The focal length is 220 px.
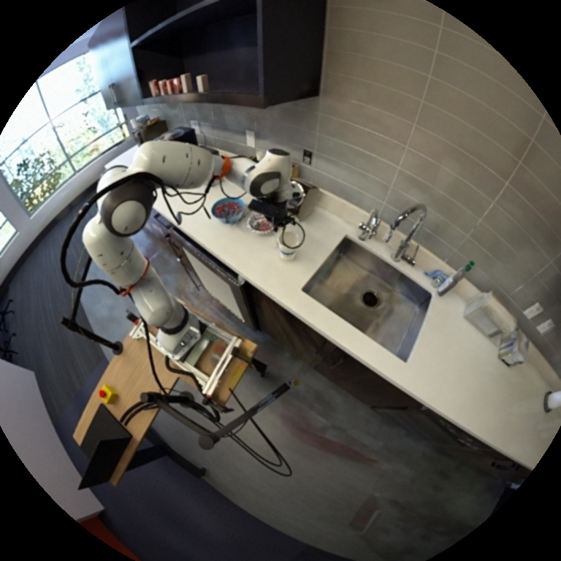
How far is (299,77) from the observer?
53.1cm

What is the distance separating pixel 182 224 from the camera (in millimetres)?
1082

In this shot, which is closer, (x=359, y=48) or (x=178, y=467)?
(x=359, y=48)

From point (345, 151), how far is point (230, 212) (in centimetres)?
64.9

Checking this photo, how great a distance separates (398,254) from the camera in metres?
0.93

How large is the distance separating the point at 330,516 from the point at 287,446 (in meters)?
0.74

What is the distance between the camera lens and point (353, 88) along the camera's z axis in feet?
1.87

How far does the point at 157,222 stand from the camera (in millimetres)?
1473

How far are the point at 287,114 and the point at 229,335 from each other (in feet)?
3.49

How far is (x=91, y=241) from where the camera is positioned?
32.7 cm

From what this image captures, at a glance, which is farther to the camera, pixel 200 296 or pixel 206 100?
pixel 200 296

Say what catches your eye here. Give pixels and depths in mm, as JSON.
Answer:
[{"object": "laptop", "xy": [104, 443], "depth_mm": 456}, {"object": "dish soap bottle", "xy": [444, 290], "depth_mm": 819}, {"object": "translucent rectangular package", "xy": [484, 318], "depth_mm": 705}]

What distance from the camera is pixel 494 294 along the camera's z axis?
0.65m

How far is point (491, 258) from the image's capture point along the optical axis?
0.63 meters

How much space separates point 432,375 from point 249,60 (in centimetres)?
164.5

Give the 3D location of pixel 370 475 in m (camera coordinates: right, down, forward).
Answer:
(0.678, 1.462, 1.068)

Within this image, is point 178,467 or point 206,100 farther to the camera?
point 178,467

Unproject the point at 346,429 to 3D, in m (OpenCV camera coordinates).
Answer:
(0.483, 1.092, 1.281)
